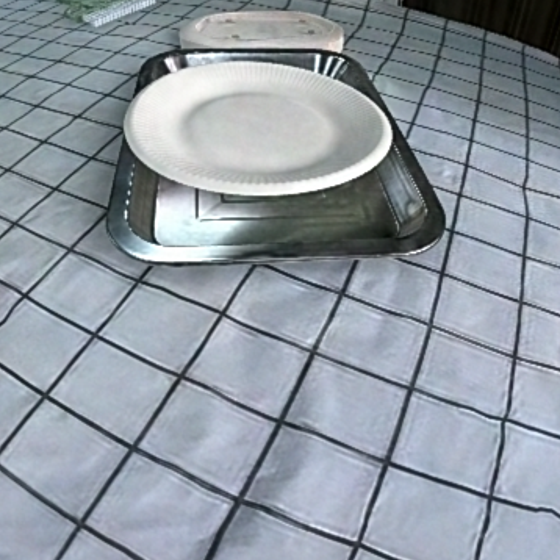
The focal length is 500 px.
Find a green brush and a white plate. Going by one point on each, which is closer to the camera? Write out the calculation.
Green brush: pixel (125, 5), depth ≈ 54.0 cm
White plate: pixel (199, 127), depth ≈ 33.0 cm
Compare the depths: 33.0 < 54.0
Answer: white plate
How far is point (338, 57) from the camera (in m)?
0.42
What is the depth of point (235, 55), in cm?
41.6
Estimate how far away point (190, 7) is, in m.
0.55
